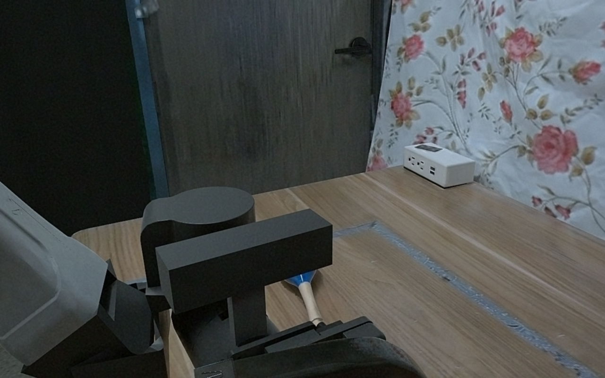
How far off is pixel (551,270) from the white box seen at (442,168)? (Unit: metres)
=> Somewhere around 0.314 m.
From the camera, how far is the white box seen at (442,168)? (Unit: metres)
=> I'd say 0.950 m.
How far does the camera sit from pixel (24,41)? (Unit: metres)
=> That's 1.693 m.
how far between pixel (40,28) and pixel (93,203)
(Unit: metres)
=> I get 0.667 m.
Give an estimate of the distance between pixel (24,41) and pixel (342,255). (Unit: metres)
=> I'd say 1.504 m.
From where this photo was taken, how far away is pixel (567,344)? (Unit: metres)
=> I'd estimate 0.548 m.
